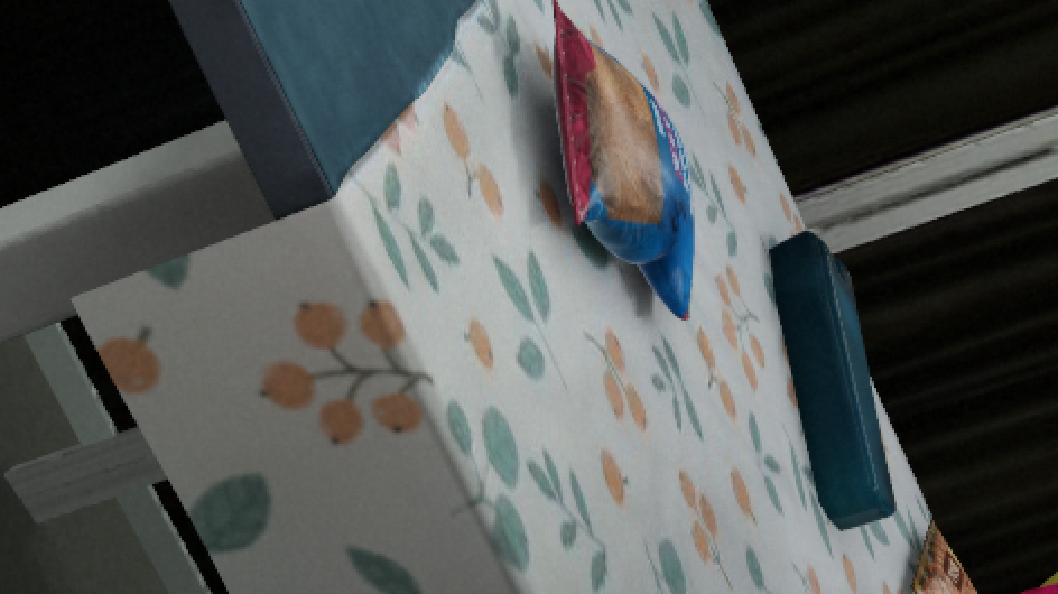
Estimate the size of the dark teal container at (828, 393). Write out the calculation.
Real size ≈ 18.0 cm
Edges: (801, 233), (860, 526)
Size in the image = √((860 − 801)² + (526 − 233)²) = 299 px
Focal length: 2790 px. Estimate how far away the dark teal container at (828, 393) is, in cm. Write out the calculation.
Depth = focal length × real size / size in the image = 2790 × 18.0 / 299 = 168.0 cm
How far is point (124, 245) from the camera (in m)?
1.382
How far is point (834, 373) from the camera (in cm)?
157.3
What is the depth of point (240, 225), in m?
1.369
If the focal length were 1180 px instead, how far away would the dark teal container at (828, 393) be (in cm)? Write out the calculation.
Depth = focal length × real size / size in the image = 1180 × 18.0 / 299 = 71.0 cm
